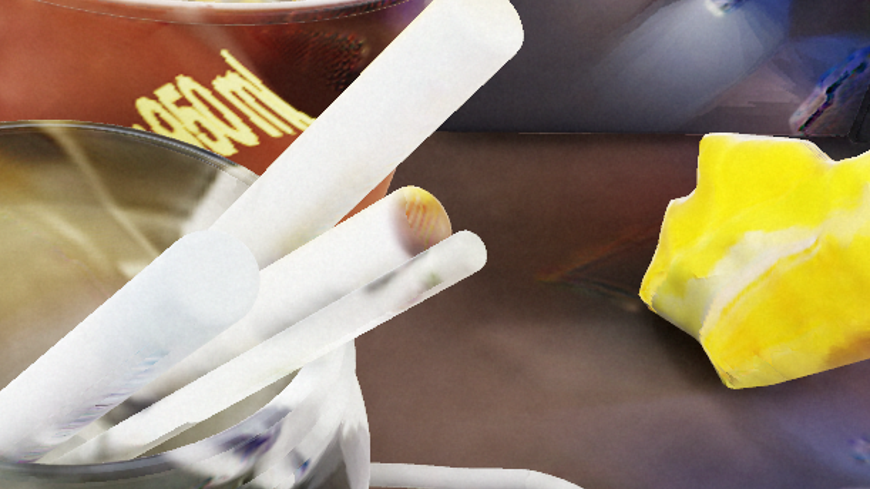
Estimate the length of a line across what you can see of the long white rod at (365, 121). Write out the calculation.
Real size ≈ 1.2 cm
Endpoints: (339, 95), (403, 159)
Size in the image = √((403 - 339)² + (159 - 95)²) = 91 px
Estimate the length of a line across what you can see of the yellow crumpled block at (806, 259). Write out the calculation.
Real size ≈ 5.6 cm
Endpoints: (773, 137), (836, 367)
Size in the image = √((836 - 773)² + (367 - 137)²) = 238 px
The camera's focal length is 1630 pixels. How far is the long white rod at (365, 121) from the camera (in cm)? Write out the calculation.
Depth = focal length × real size / size in the image = 1630 × 1.2 / 91 = 21.5 cm
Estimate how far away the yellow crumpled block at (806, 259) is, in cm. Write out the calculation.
Depth = focal length × real size / size in the image = 1630 × 5.6 / 238 = 38.4 cm
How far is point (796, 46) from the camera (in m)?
0.463
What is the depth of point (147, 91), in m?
0.260
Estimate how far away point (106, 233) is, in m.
0.251
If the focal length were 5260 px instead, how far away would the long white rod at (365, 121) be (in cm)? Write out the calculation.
Depth = focal length × real size / size in the image = 5260 × 1.2 / 91 = 69.4 cm
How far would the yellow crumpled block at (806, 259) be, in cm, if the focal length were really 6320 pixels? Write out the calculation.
Depth = focal length × real size / size in the image = 6320 × 5.6 / 238 = 148.7 cm
